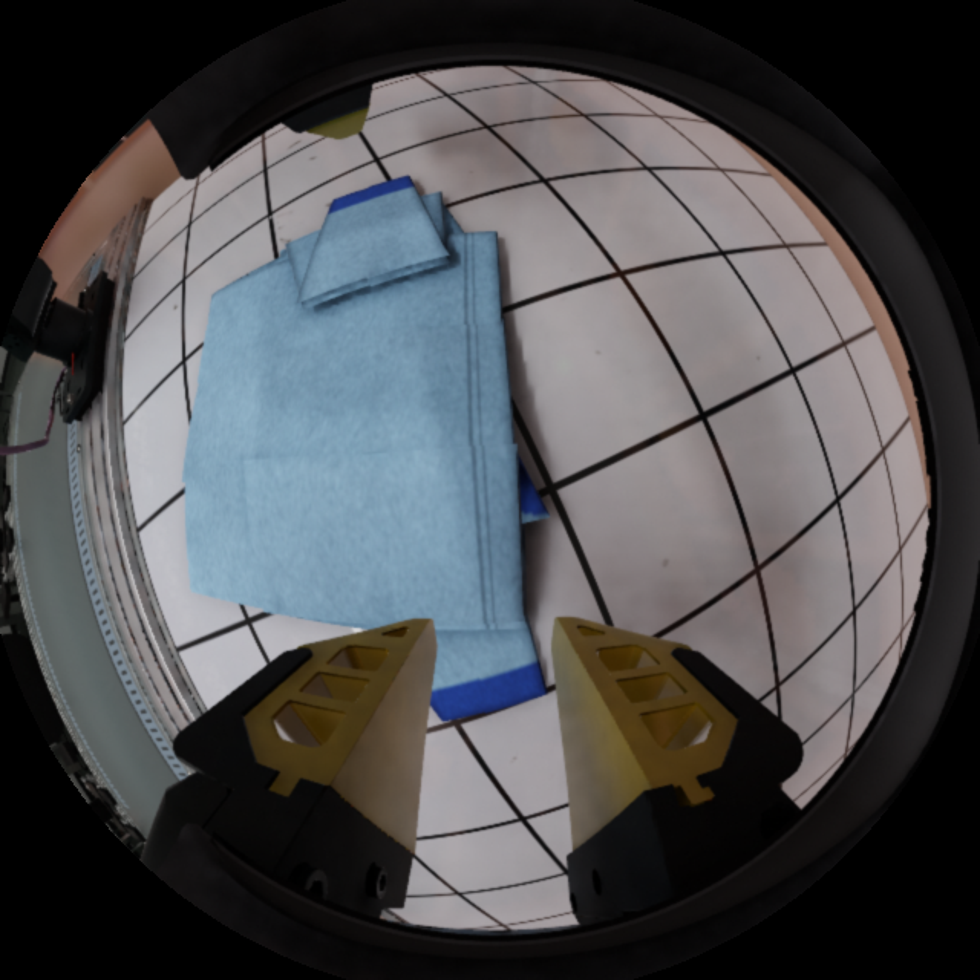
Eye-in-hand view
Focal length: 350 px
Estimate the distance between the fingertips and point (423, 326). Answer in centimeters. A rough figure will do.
I'd put it at 15 cm.
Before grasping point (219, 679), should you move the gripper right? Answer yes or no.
No
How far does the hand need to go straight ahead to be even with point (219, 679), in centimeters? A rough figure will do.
Roughly 4 cm ahead of the tips.
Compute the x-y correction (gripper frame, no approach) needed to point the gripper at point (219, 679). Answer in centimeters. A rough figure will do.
The in-plane displacement from the gripper axis to point (219, 679) amounts to 20 cm left and 12 cm down.
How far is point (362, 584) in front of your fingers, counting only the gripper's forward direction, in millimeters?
Around 55 mm forward.
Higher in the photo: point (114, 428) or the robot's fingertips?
Point (114, 428) is higher in the photo.
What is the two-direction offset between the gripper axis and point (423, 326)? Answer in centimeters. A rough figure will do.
The sideways and vertical offset from the gripper's axis to point (423, 326) is 4 cm left and 8 cm up.
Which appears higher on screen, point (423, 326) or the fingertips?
Point (423, 326) is higher in the photo.
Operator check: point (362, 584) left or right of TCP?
left
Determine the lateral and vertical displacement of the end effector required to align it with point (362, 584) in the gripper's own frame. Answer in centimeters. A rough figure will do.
Move the gripper 6 cm left and 3 cm down.
